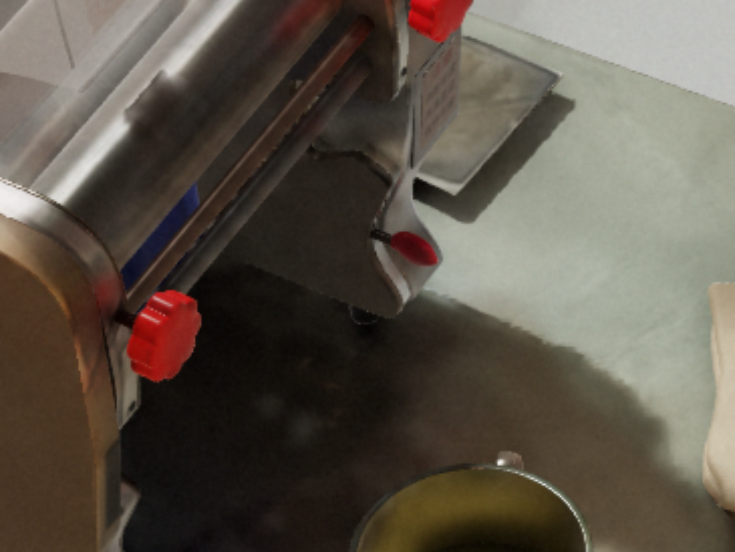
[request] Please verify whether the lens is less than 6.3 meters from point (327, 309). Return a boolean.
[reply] True
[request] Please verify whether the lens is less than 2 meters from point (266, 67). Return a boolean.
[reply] False
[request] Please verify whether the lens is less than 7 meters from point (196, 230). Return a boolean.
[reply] True
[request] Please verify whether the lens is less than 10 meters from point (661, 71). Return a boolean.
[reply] True
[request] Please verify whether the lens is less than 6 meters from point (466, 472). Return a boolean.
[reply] True
